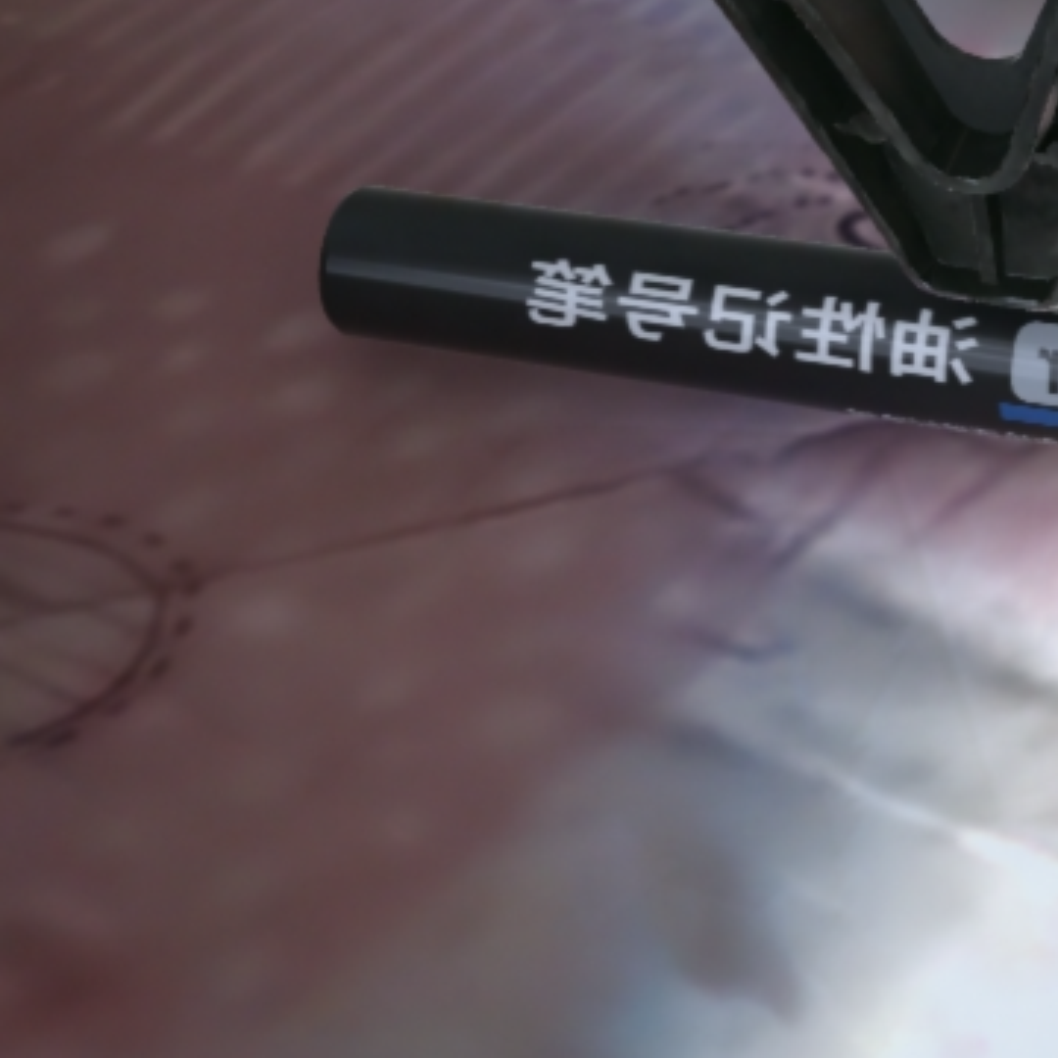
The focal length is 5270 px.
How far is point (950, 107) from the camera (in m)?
0.39
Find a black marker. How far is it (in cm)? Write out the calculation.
Position in the image: (950, 354)
Opposite edges: (831, 411), (854, 247)
Apparent size = sqrt((854 - 831)**2 + (411 - 247)**2) = 166 px
Actual size ~ 1.4 cm
Depth = focal length * actual size / apparent size = 5270 * 1.4 / 166 = 44.4 cm
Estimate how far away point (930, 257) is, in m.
0.40
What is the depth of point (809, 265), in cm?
43.3
